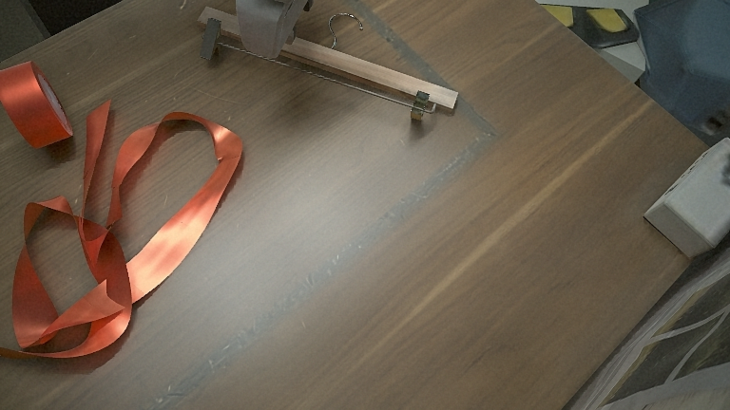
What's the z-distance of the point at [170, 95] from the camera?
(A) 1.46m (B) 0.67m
B
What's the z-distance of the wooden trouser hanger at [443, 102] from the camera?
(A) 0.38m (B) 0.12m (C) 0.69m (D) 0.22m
C
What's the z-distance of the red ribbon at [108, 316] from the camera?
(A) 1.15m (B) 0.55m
B
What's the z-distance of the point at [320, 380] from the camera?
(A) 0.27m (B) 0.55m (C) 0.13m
B
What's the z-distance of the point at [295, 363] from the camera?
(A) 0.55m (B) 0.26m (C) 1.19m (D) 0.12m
A
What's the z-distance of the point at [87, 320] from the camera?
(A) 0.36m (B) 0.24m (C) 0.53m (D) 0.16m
C
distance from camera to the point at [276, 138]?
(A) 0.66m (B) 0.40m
A
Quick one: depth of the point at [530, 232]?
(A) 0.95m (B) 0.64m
B
